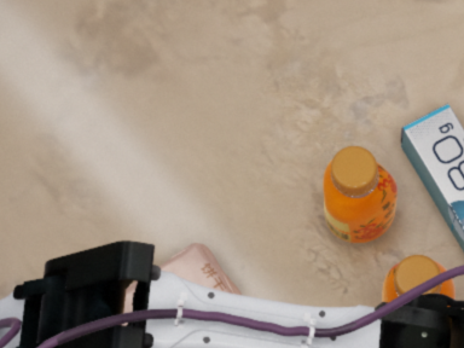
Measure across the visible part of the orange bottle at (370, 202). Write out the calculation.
True size ≈ 6.7 cm
Opposite edges: (323, 200), (396, 204)
Size in pixels = sqrt((396 - 323)^2 + (204 - 200)^2) = 73 px
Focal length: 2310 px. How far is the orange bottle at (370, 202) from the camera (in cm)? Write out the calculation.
Distance from the camera = focal length * true size / size in pixels = 2310 * 6.7 / 73 = 212.0 cm
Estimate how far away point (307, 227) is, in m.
2.080
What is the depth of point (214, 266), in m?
2.036
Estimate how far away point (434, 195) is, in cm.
207.6
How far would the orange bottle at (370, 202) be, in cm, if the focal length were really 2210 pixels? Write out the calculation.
Distance from the camera = focal length * true size / size in pixels = 2210 * 6.7 / 73 = 202.8 cm
